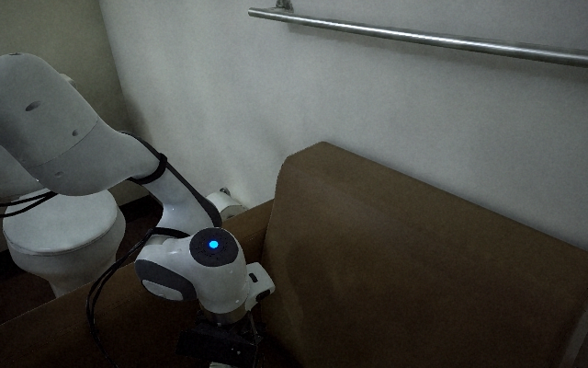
Prompt: Estimate the camera's range to point (x=141, y=198). Report lengths in inches. Tell me briefly.
Response: 87.9 inches.

Prompt: For the log: distance between point (x=450, y=309) and point (x=505, y=295), in inches? Tell me briefly.
Response: Estimated: 3.1 inches.

Prompt: Report the point-to-point distance between point (x=317, y=85) and point (x=525, y=91). Report lengths in inches. Tell me briefly.
Response: Best guess: 16.6 inches.

Prompt: Where along the depth axis is point (x=505, y=295), counting from the camera, in inches? Answer in a sentence.
Response: The camera is 21.4 inches from point (x=505, y=295).

Prompt: Tell me which of point (x=215, y=62) and point (x=317, y=85) sits nearer to the lens. Answer in a sentence.
Response: The nearer one is point (x=317, y=85).

Prompt: In the actual world, point (x=215, y=62) is how far from point (x=207, y=286), in inches? Answer in a sentence.
Response: That's roughly 29.5 inches.

Prompt: how about point (x=525, y=91), is it farther than 9 inches from the camera
(yes/no)
Response: Yes.

Prompt: Distance of point (x=450, y=309) from the lens, in inches? Tell me briefly.
Response: 23.4 inches.

